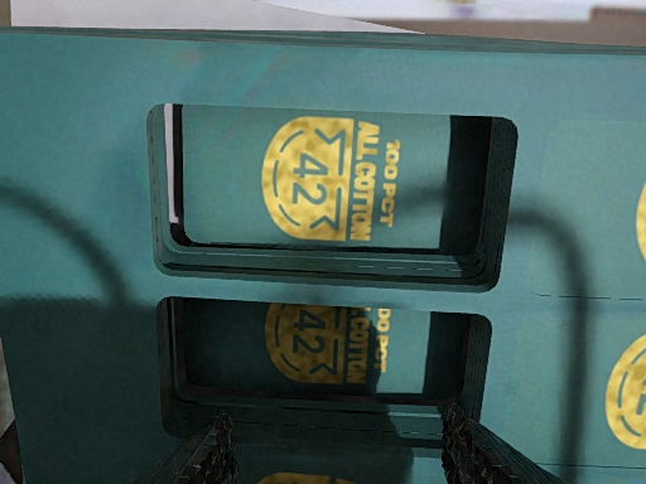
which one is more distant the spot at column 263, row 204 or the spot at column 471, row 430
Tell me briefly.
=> The spot at column 263, row 204 is further.
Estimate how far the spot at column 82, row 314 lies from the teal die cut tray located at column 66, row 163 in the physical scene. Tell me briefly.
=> Looks like 3.7 cm.
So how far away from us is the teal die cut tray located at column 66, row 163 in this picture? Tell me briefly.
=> That's 13.8 cm.
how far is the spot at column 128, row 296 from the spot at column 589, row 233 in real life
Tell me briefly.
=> About 10.7 cm.
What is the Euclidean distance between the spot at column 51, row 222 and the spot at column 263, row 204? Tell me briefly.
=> Estimated: 5.2 cm.
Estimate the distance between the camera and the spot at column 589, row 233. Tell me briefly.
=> The spot at column 589, row 233 sits about 13.7 cm away.
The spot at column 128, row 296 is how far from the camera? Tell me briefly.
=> Estimated at 14.7 cm.
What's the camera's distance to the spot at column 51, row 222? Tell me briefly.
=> Depth: 14.2 cm.
